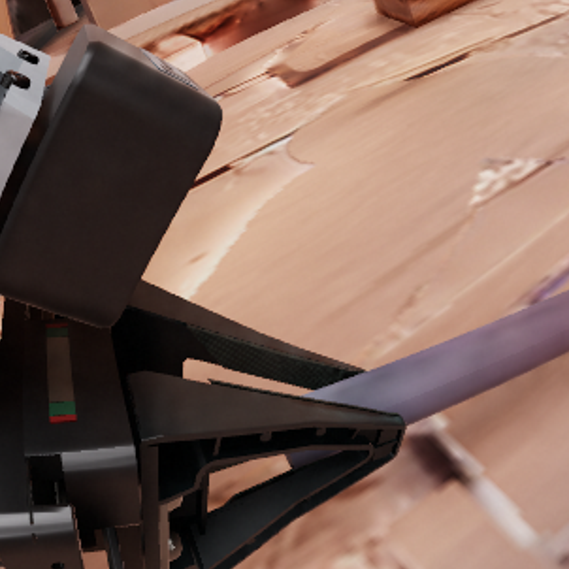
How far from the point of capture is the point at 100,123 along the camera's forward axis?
0.074 metres

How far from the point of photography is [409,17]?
1.850ft

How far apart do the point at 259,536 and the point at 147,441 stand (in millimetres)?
64

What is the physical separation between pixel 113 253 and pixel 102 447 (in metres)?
0.036

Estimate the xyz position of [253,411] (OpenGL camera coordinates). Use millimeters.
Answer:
(-7, -27, -125)

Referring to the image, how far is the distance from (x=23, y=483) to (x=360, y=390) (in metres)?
0.097

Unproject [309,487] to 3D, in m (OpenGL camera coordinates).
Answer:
(0.007, -0.054, -0.150)

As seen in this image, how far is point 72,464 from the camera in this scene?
0.306 ft

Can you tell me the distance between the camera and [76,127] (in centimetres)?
7.3

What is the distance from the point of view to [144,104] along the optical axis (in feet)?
0.247

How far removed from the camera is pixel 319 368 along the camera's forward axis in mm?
164

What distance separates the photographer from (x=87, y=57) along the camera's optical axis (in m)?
0.071

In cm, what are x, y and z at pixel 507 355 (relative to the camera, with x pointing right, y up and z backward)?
(6.8, -2.2, -16.9)

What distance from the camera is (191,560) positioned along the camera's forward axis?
0.427ft

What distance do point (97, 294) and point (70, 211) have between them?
0.014 meters

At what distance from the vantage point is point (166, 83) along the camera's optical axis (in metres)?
0.078

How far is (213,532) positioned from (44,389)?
2.51 inches
